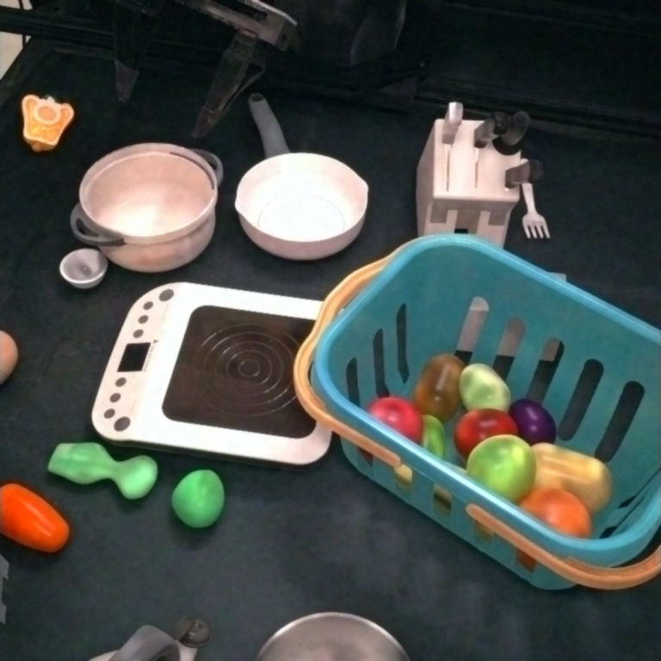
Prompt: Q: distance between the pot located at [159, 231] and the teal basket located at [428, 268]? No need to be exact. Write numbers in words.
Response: twenty-eight centimetres

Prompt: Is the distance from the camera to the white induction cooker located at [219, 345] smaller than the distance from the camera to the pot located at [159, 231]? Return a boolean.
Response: true

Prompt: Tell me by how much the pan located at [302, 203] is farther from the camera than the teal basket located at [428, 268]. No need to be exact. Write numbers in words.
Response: nineteen centimetres

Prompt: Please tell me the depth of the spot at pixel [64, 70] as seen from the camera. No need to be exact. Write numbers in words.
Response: one hundred three centimetres

